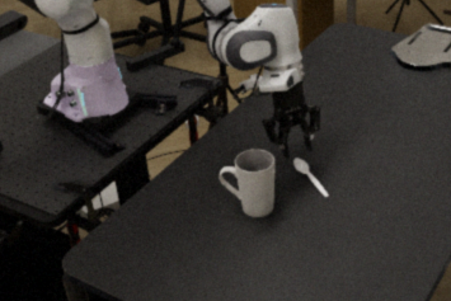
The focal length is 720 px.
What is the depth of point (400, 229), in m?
1.498
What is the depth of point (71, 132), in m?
1.822
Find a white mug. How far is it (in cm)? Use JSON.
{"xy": [258, 168], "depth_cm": 157.4}
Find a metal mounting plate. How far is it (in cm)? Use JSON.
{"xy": [432, 46], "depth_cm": 214.8}
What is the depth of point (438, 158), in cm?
170.1
